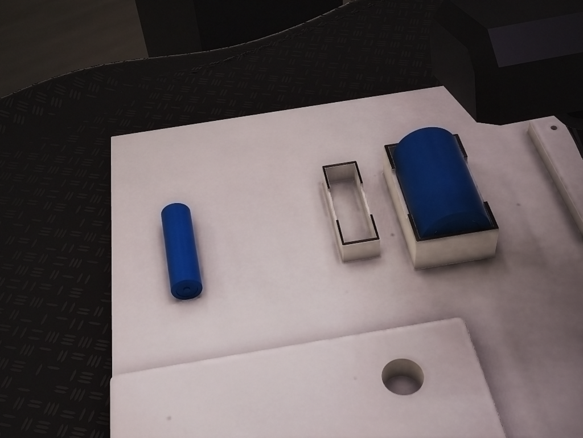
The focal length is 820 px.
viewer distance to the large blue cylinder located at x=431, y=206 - 0.37 m.
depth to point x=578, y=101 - 0.25 m.
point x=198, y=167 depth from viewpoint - 0.44 m.
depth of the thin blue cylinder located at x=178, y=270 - 0.38 m.
